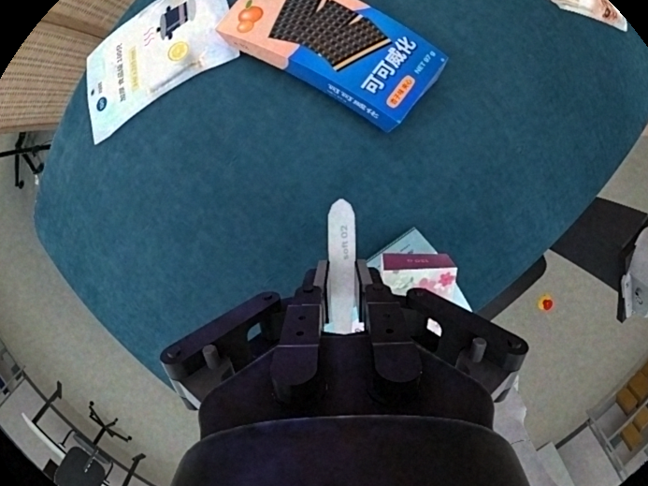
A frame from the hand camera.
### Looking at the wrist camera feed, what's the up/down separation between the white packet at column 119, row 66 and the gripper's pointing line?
Up: 24.4 centimetres.

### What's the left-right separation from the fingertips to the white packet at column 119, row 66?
Left: 30.2 centimetres.

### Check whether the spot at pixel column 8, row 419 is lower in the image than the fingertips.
Yes.

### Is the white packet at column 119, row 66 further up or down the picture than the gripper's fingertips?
Up.

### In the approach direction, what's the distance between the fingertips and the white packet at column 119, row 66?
14.2 centimetres.

